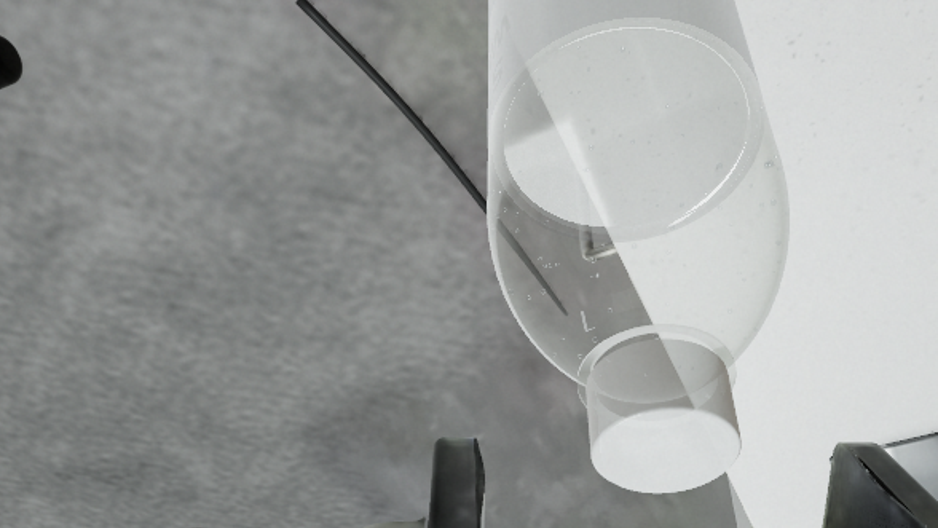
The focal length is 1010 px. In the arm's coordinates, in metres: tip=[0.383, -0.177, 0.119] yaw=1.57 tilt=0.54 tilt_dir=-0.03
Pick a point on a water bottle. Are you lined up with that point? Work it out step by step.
Water bottle: pixel (595, 235)
Spot straight below the gripper: (619, 264)
Error right in the image: about -0.005 m
Error up in the image: about 0.002 m
Image right, in the arm's axes = (cos(yaw), sin(yaw)) = (cos(1.57), sin(1.57)) = (0.001, 1.000)
Image up, in the arm's axes = (-sin(yaw), cos(yaw)) = (-1.000, 0.001)
Move = error right * image right + error up * image up = -0.005 * (0.001, 1.000) + 0.002 * (-1.000, 0.001) = (-0.002, -0.005) m
Target = tip + move = (0.383, -0.177) + (-0.002, -0.005) = (0.381, -0.182) m
Distance to move = sqrt((-0.002)^2 + (-0.005)^2) = 0.005 m
Lined up (within 0.02 m)? 0.005 < 0.02, so yes
